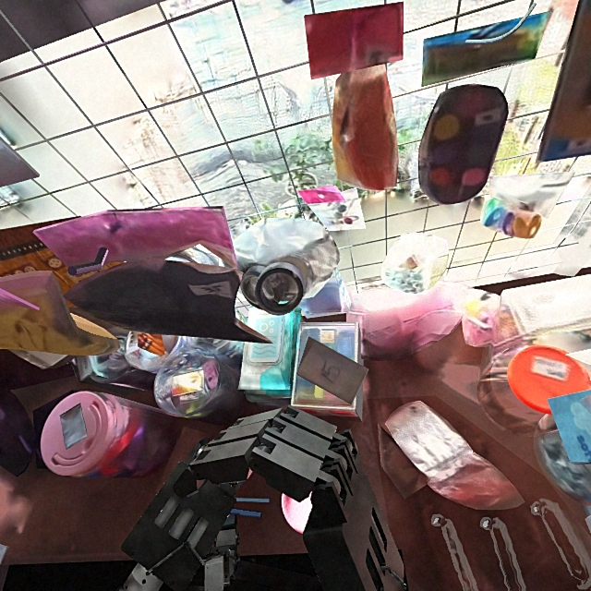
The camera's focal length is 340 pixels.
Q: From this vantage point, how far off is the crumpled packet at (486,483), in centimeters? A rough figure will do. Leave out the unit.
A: 52
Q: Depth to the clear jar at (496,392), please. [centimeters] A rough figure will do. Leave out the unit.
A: 49
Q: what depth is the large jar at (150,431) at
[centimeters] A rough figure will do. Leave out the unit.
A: 61
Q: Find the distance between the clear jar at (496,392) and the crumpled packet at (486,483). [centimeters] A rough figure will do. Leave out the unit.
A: 15
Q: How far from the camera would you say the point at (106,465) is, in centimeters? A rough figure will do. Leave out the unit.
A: 53
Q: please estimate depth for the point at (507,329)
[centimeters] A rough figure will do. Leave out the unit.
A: 54
